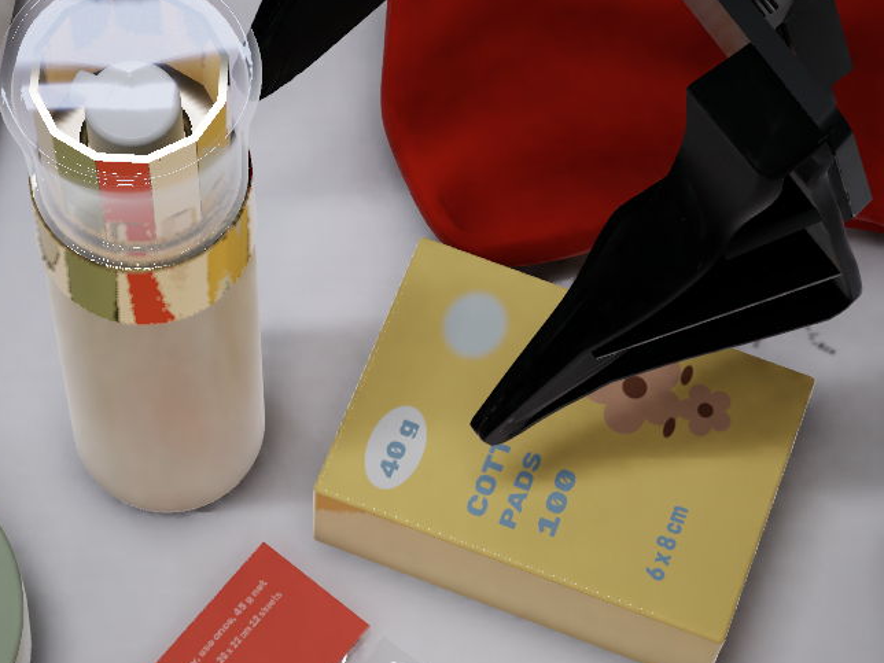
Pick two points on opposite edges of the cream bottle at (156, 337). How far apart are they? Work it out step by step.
Physical span ≈ 4.1 cm
Edges: (59, 349), (259, 325)
Span in pixels = sqrt((259 - 59)^2 + (349 - 325)^2) = 201 px
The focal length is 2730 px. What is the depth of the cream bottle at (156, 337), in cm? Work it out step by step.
Depth = focal length * physical span / span in pixels = 2730 * 4.1 / 201 = 55.7 cm
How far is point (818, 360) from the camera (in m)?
0.63
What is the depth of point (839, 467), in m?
0.62
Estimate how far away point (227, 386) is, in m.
0.56
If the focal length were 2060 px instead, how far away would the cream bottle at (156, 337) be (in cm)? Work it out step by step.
Depth = focal length * physical span / span in pixels = 2060 * 4.1 / 201 = 42.0 cm
